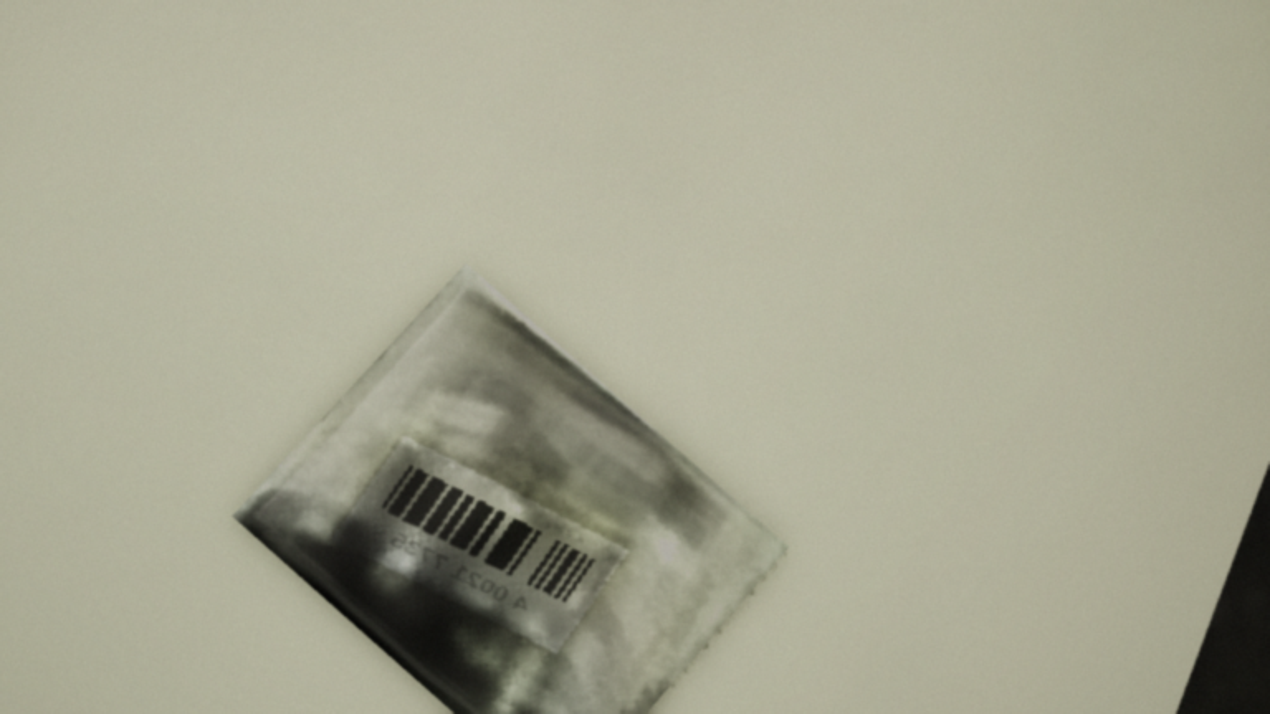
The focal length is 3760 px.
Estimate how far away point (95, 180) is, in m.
1.06
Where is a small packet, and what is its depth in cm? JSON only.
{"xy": [434, 485], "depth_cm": 103.9}
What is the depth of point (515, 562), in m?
1.04
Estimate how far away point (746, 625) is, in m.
1.04
